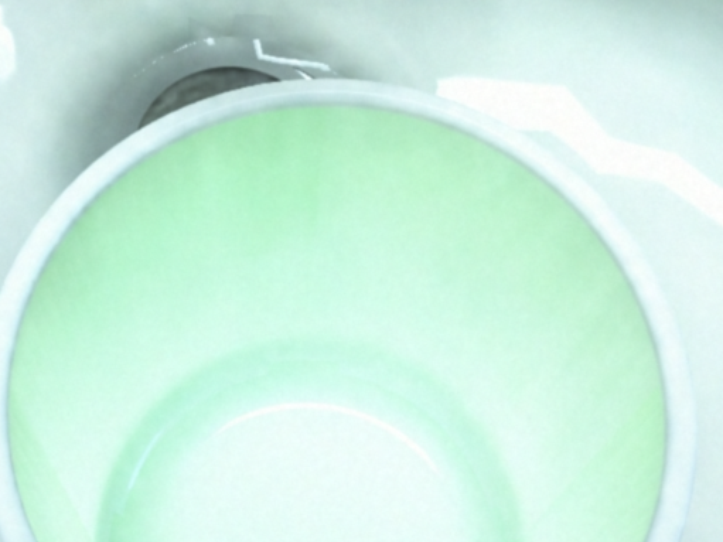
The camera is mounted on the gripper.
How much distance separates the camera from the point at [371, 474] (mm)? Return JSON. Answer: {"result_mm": 218}
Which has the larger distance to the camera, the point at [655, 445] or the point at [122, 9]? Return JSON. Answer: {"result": "point at [122, 9]"}
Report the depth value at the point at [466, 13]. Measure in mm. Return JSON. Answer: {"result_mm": 249}
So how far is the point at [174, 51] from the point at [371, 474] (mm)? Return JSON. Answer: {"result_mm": 92}
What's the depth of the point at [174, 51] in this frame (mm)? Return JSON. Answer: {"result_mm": 254}
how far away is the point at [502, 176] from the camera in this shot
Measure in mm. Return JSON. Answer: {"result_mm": 158}
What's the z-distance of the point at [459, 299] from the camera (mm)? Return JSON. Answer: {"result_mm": 189}
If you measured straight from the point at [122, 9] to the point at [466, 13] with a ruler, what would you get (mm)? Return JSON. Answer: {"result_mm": 65}
